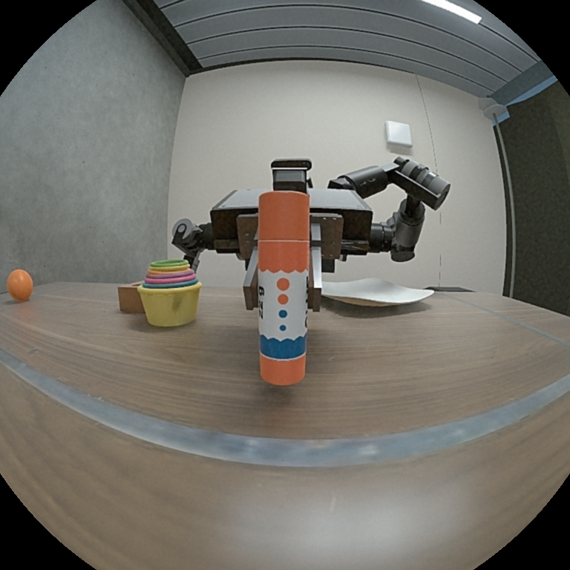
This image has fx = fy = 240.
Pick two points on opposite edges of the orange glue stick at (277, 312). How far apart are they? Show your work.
Real size ≈ 2.7 cm
Edges: (258, 312), (308, 312)
Apparent size = 308 - 258 = 50 px
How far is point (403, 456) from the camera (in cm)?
8.0
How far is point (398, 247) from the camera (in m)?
0.767
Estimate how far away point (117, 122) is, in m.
0.776
